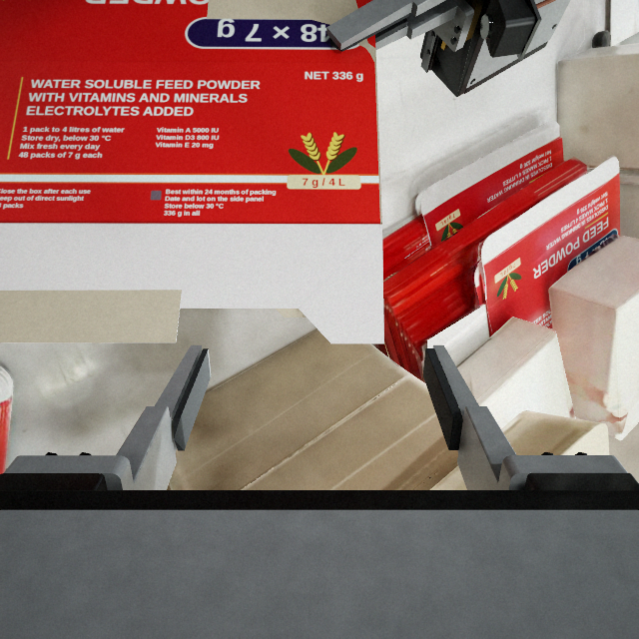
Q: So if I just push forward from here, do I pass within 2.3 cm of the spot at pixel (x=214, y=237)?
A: nope
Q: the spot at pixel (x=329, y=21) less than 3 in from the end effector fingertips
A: nope
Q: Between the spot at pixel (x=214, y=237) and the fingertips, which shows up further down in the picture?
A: the fingertips
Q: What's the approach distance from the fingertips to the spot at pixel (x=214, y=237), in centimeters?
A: about 6.8 cm
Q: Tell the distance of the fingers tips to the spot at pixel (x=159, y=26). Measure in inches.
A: about 8.3 in
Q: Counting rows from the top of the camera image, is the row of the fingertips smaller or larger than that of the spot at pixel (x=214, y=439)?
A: smaller
